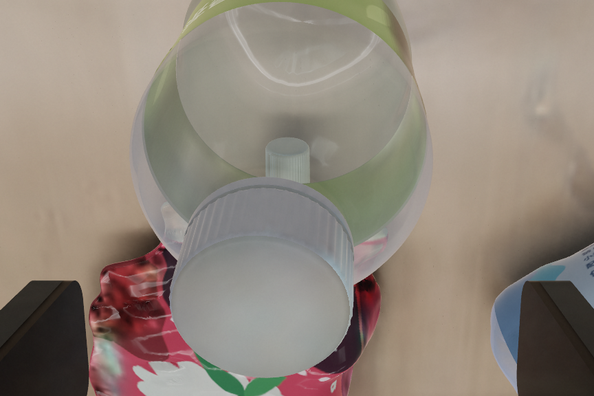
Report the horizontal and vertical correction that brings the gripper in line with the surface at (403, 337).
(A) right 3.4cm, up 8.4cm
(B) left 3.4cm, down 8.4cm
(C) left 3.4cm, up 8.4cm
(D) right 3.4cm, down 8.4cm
(D)
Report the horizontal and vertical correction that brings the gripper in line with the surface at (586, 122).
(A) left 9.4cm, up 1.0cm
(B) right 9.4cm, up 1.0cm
(B)
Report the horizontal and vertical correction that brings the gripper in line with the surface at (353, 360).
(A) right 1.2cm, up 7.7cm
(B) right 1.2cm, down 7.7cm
(B)
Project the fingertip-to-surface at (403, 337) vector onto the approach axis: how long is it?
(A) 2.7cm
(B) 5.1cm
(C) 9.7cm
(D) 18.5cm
(D)
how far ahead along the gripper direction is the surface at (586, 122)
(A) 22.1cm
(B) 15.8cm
(B)
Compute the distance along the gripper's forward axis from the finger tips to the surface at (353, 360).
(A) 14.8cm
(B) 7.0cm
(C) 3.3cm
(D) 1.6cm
(A)
